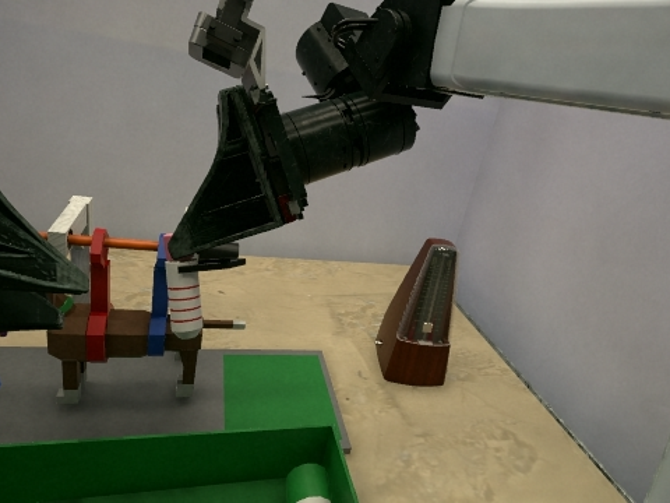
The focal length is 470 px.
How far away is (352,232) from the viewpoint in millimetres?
962

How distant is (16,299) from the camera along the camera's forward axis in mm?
338

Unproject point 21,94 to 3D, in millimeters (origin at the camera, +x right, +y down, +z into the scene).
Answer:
(-461, -232, 724)

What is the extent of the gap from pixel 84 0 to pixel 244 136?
21.33 inches

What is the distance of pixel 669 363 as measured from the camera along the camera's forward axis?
559 mm

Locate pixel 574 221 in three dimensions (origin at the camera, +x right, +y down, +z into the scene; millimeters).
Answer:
(377, -47, 717)

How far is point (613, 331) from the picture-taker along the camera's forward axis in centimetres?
63.8

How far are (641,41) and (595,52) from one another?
0.021m

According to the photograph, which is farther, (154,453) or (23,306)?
(154,453)

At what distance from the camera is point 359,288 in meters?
0.890

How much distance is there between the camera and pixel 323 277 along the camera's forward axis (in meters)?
0.904

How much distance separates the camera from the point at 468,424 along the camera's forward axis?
1.982 feet

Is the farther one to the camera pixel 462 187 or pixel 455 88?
pixel 462 187

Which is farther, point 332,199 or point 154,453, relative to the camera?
point 332,199

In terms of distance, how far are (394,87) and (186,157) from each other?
56.1cm

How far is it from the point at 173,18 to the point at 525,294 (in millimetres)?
725

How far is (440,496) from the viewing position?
49.5cm
